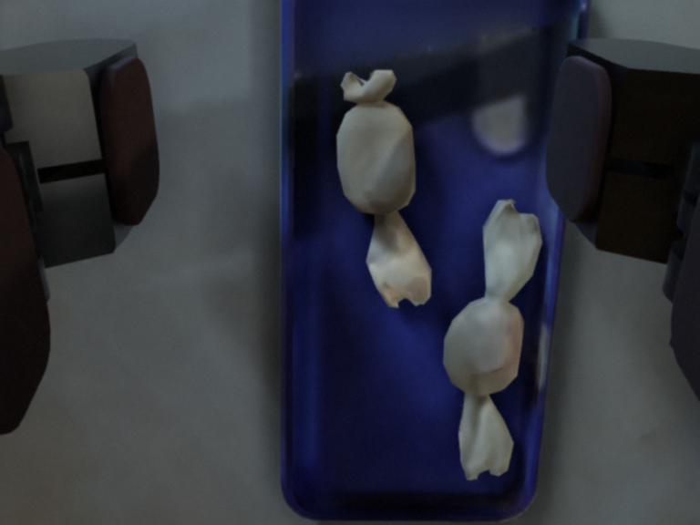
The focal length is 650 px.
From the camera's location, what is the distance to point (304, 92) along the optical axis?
6.91 inches

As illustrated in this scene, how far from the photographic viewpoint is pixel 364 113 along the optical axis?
0.166 metres

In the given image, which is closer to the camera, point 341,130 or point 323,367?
point 341,130

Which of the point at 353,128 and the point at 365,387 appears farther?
the point at 365,387

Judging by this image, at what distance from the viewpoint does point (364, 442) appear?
0.202 meters

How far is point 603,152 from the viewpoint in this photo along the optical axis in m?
0.116

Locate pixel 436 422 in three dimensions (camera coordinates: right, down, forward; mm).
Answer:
(27, 49, 201)

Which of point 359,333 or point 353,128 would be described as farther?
point 359,333

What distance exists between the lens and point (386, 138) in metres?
0.166

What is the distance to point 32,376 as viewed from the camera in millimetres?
77

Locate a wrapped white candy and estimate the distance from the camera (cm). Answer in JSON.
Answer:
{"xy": [372, 169], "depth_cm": 17.0}

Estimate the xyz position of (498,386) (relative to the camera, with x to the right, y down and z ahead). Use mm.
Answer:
(43, 36, 189)

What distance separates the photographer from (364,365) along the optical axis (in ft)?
0.642

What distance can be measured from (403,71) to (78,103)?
0.093 meters

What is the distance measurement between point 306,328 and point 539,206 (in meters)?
0.076

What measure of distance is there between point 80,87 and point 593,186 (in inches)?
3.58

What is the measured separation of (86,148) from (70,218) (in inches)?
0.50

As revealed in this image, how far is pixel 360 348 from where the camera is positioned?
0.194 metres
